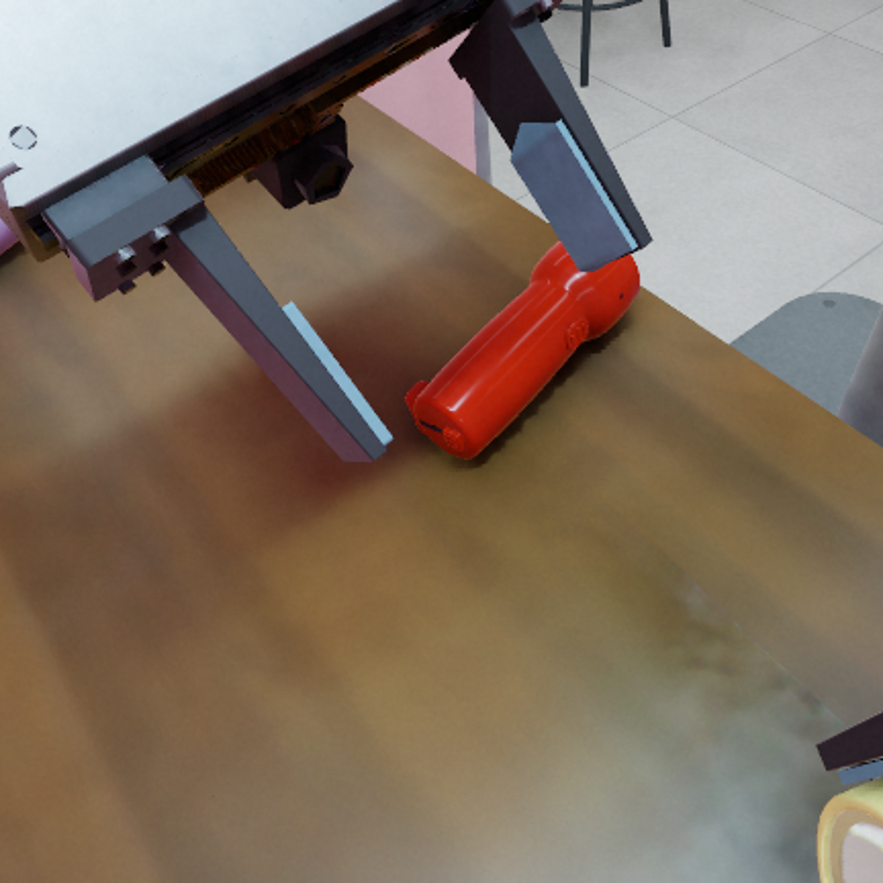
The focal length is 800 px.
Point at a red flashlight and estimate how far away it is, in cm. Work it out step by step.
Position in the image: (444, 407)
Edge pixels: (497, 314), (555, 372)
Span in pixels = √((555 − 497)² + (372 − 314)²) = 82 px
True span ≈ 3.5 cm
Depth = focal length × true span / span in pixels = 800 × 3.5 / 82 = 34.1 cm
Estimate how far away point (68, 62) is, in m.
0.152
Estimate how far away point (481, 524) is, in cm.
31.9
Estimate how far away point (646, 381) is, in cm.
36.3
